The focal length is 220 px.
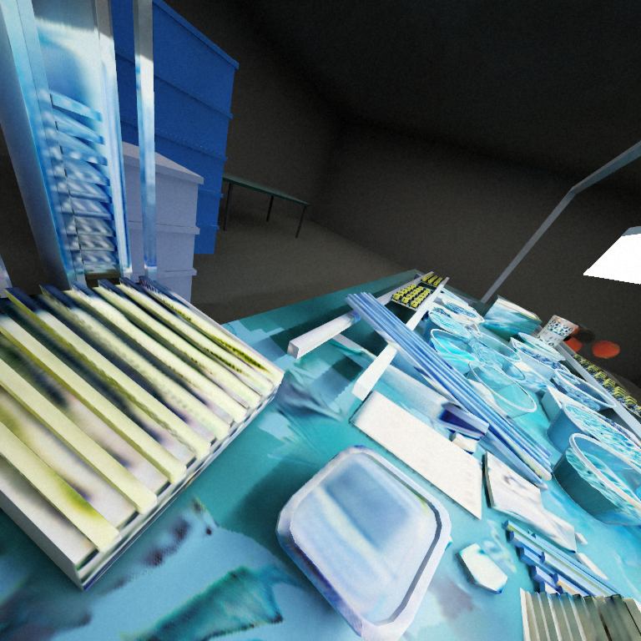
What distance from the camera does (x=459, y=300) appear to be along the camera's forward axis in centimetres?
127.0

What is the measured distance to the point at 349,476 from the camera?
236mm

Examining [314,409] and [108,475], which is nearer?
[108,475]

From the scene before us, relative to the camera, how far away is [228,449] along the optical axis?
10.40 inches

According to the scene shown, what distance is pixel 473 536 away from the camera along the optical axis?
0.922 feet

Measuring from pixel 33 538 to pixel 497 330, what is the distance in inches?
59.44

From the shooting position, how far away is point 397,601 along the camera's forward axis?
0.174 m

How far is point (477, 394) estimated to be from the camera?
0.478 meters

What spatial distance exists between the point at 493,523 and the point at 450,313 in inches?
31.91

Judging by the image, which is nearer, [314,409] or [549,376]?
[314,409]

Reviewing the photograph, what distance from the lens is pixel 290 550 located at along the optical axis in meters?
0.178

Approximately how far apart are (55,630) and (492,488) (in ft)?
1.591

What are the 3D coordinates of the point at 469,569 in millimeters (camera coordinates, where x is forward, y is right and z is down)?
(241, 165, 276)

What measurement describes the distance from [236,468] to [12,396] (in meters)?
0.206

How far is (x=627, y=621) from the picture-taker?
18.9 centimetres

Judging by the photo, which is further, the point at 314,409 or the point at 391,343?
the point at 391,343

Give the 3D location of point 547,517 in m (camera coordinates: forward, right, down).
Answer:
(0.331, 0.345, 0.301)

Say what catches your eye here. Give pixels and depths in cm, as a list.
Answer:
- translucent plastic box (379, 532): 20.5 cm
- flat white rectangular panel (436, 466): 33.9 cm
